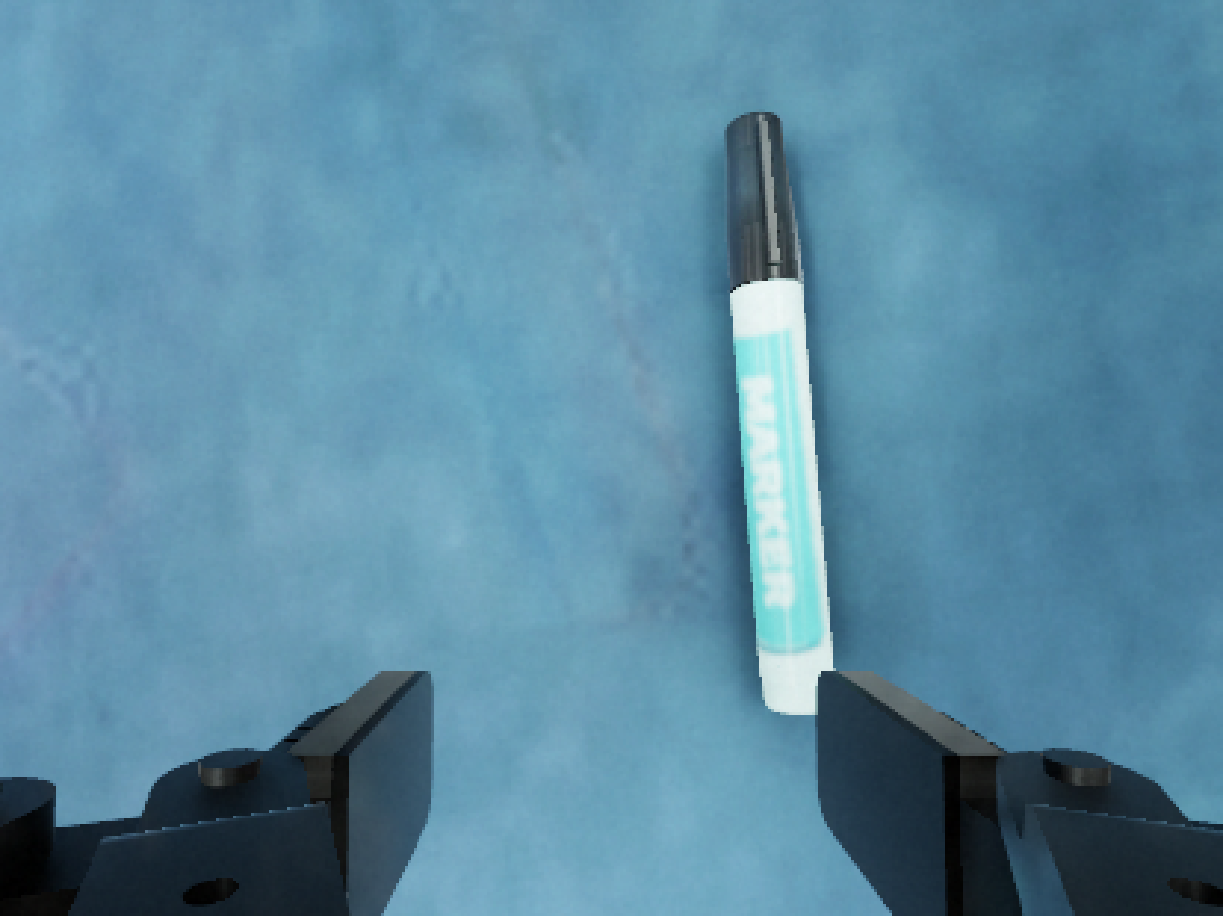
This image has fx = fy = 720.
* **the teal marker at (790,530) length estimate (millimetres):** 101
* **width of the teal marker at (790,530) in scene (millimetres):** 16
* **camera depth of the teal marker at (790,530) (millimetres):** 166
